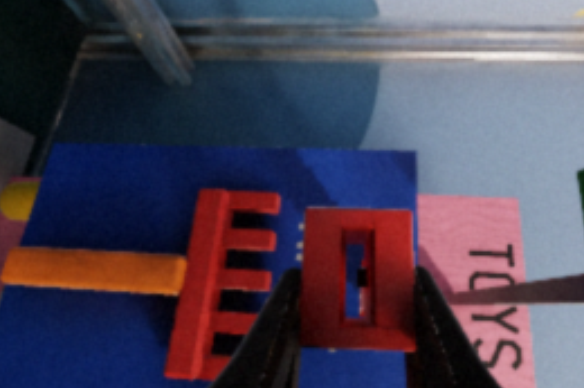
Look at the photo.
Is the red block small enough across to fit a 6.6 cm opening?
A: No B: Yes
B
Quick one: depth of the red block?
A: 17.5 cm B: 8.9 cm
B
